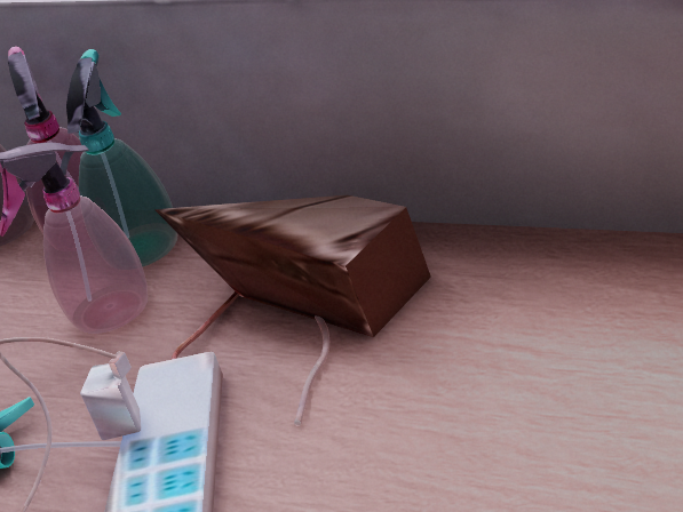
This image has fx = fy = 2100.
Camera-to-white plug charger located at x=120, y=410 range?
A. 1.71 metres
B. 3.23 metres
Answer: A.
Quick one: depth of the pink spray bottle located at x=110, y=300?
A. 1.25 metres
B. 4.20 metres
C. 1.87 metres
D. 2.80 metres
Answer: C.
Is the spot at pixel x=152, y=289 or the spot at pixel x=404, y=458 the nearer one?
A. the spot at pixel x=404, y=458
B. the spot at pixel x=152, y=289
Answer: A.
